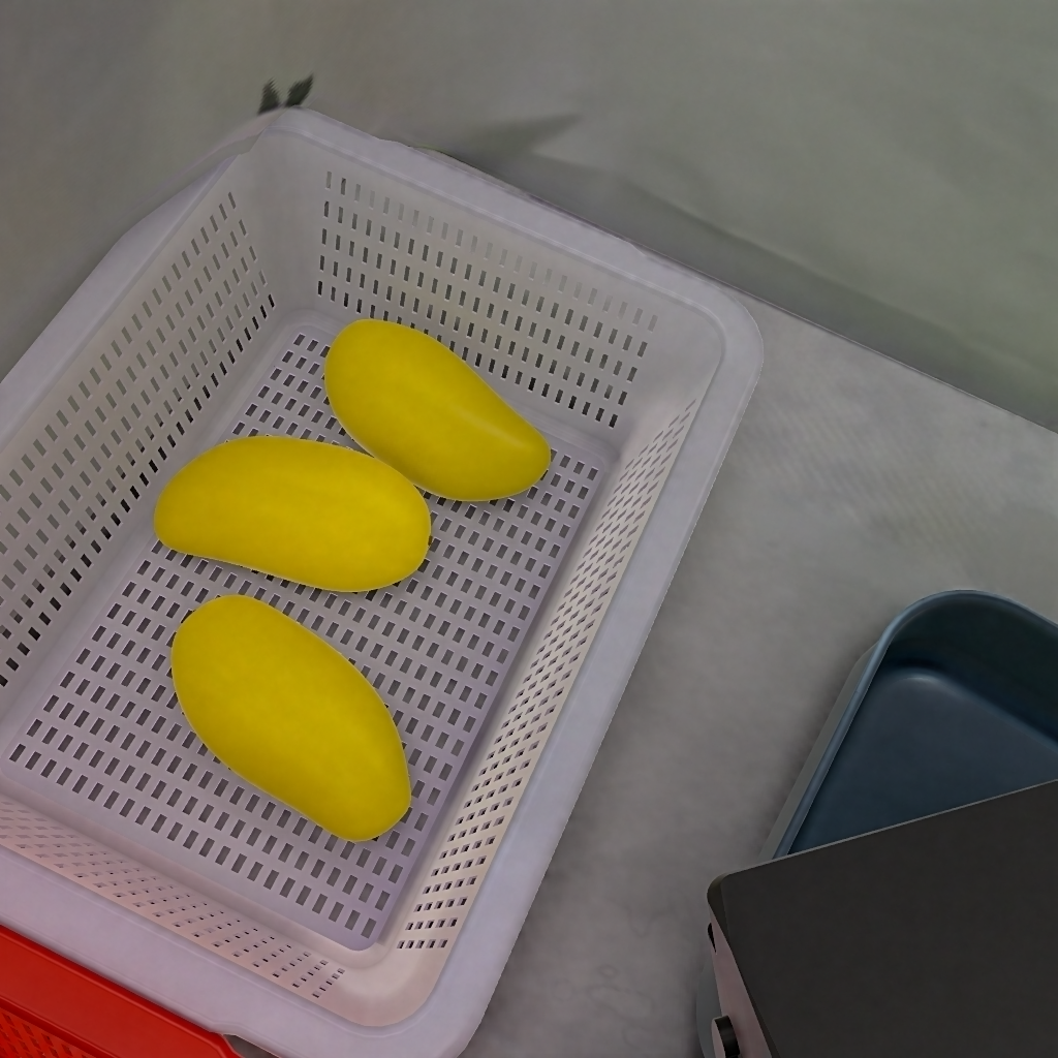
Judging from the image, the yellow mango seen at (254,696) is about 0.12m long.
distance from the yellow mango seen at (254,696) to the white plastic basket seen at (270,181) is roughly 0.24m
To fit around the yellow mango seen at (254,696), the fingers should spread 0.06m.
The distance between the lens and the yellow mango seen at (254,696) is 0.45m.
